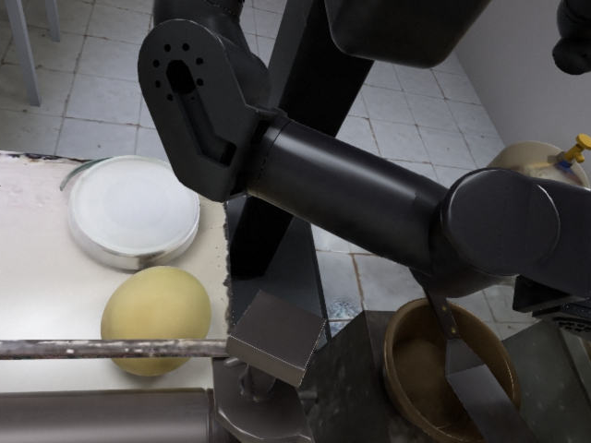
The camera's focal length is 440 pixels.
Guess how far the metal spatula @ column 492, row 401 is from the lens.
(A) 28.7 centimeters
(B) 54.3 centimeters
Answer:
B
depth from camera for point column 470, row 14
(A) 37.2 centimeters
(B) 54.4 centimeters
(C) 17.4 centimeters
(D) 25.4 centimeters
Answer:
B
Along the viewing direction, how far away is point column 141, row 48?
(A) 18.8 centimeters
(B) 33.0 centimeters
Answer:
B
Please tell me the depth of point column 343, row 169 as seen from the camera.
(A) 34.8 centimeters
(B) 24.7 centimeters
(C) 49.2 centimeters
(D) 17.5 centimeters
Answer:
A
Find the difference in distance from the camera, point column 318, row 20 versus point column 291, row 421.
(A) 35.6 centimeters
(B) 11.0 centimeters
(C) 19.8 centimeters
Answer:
A
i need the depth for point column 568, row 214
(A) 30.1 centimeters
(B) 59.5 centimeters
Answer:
A
